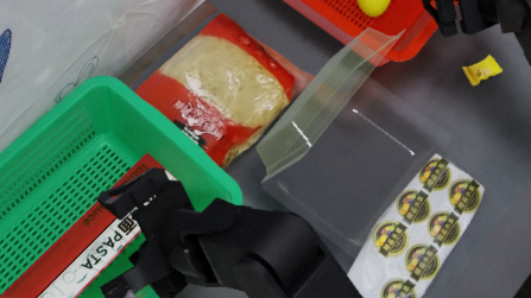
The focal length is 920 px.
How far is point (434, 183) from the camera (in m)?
1.29
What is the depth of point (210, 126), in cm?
124.3
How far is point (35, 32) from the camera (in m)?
0.98
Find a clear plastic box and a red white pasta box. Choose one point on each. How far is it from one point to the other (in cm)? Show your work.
Clear plastic box: at (355, 139), depth ~ 130.1 cm
Red white pasta box: at (95, 246), depth ~ 111.7 cm
Gap in the image plane ~ 34.5 cm
Depth gap = 130.1 - 111.7 = 18.4 cm
Straight-line distance = sqrt(gap in the image plane**2 + depth gap**2) = sqrt(34.5**2 + 18.4**2) = 39.1 cm
